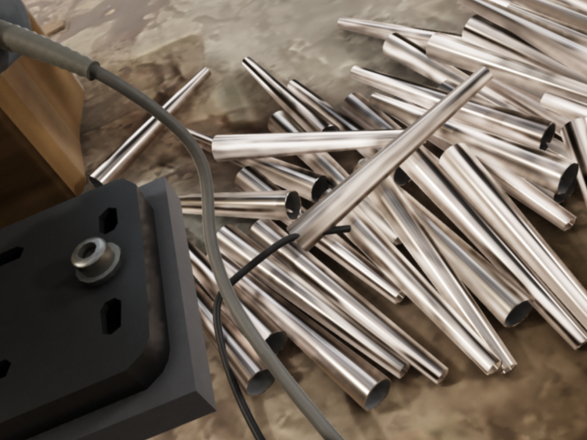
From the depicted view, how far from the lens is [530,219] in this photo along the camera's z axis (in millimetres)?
347

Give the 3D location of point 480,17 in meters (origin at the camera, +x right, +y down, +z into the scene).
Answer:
(0.139, -0.151, 0.421)

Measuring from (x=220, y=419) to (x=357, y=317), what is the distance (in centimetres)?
9.8

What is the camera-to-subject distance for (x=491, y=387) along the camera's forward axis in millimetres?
291

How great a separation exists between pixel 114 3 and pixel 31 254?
65.4 centimetres

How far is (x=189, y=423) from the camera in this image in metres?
0.327

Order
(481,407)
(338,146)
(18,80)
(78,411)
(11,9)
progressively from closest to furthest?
(78,411)
(481,407)
(11,9)
(338,146)
(18,80)

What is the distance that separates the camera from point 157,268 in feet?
0.510

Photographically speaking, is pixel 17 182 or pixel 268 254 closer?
pixel 268 254

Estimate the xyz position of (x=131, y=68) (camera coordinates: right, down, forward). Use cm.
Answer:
(-17.3, -16.3, 60.7)

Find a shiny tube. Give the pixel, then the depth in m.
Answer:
(380, 168), 0.349 m

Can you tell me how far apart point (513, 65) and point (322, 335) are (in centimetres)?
22.8

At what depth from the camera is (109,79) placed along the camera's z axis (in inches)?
12.23

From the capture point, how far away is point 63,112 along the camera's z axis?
1.757ft

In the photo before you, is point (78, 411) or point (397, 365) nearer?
point (78, 411)

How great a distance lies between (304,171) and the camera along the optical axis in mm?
402

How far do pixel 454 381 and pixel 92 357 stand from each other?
0.719 ft

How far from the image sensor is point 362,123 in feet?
1.397
